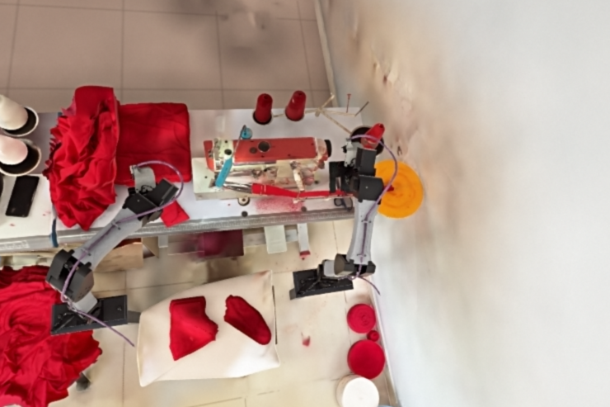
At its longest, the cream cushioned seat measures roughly 0.54 m.
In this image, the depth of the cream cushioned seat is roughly 1.70 m.
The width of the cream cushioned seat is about 0.37 m.
